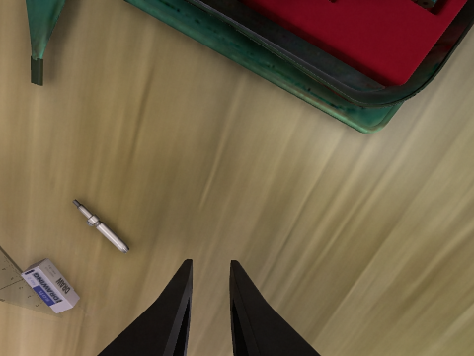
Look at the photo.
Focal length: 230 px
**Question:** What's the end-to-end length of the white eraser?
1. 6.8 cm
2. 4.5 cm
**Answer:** 2

